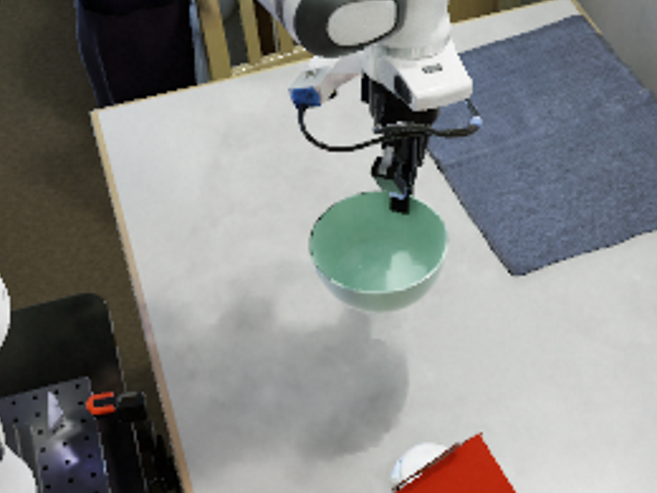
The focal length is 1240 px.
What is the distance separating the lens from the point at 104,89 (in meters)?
2.784

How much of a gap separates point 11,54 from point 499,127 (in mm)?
1787

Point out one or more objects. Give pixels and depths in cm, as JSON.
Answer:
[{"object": "dark blue placemat", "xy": [526, 165], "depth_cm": 166.3}, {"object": "mint green bowl", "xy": [352, 256], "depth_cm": 141.1}]

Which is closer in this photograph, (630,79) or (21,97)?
(630,79)

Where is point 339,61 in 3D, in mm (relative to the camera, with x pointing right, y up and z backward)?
(12, 191, -1286)

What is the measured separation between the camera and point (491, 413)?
4.600 feet

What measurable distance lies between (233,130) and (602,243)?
0.537 m

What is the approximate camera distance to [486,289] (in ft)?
5.003

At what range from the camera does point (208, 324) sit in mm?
1513

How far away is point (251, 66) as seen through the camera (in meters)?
2.228

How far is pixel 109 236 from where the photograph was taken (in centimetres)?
267.5

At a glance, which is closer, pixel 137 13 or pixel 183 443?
pixel 183 443

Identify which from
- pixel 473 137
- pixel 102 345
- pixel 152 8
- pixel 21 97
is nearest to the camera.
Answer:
pixel 102 345

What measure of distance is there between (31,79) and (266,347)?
1.788 meters

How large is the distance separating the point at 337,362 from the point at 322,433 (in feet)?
0.328

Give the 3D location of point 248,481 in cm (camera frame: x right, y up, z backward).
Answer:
(-8.7, -25.7, -136.0)

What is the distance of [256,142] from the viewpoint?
5.676 ft

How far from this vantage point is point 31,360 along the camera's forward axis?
1.490 meters
